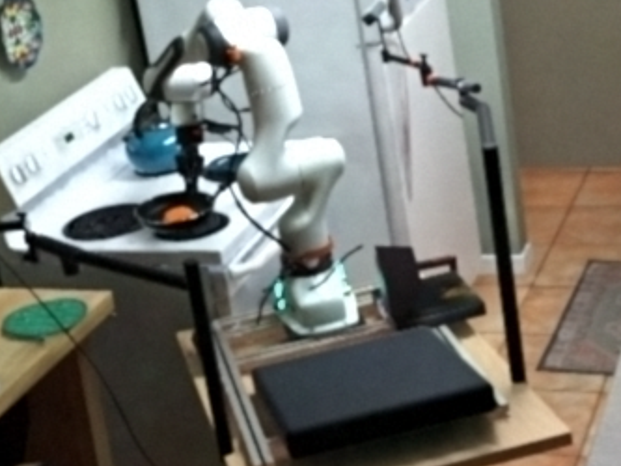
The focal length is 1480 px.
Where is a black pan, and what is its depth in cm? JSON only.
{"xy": [155, 222], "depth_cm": 362.7}
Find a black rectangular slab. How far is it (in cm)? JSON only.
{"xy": [327, 392], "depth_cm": 287.4}
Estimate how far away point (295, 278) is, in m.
3.319
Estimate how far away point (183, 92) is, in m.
3.683
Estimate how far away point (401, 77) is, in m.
4.252
